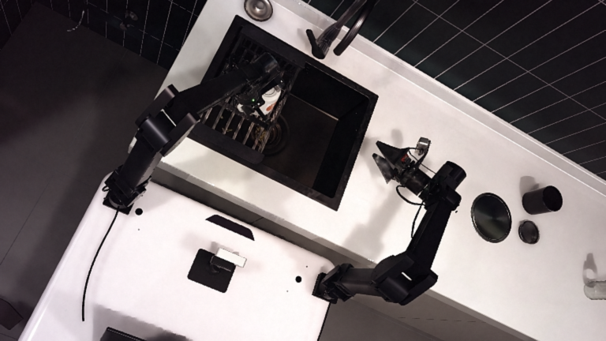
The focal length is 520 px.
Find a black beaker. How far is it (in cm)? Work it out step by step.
Location: (551, 199)
Opposite edges: (540, 188), (544, 213)
Size in the image = √((544 - 540)² + (213 - 188)²) = 25 px
True size ≈ 8.0 cm
Distance = focal length × true size / size in the image = 520 × 8.0 / 25 = 166.4 cm
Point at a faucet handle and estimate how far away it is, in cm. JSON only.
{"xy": [319, 53], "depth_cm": 147.9}
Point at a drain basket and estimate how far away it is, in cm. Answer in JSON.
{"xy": [264, 43], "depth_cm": 151.1}
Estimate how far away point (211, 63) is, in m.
1.439
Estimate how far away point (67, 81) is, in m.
2.096
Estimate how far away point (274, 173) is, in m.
1.431
